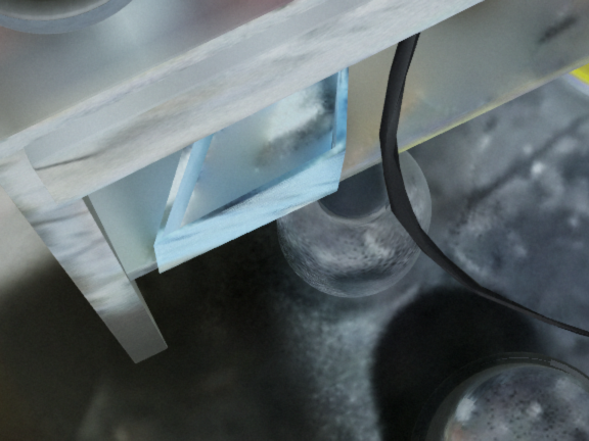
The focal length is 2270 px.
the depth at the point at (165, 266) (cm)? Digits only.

76.0

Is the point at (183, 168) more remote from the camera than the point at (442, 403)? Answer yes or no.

no

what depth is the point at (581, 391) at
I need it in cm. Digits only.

89.7

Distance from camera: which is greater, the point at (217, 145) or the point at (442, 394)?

point at (442, 394)

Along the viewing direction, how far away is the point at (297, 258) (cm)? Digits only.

93.2

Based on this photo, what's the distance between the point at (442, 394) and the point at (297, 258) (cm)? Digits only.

9.0

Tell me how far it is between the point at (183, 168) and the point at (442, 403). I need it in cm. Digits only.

29.0

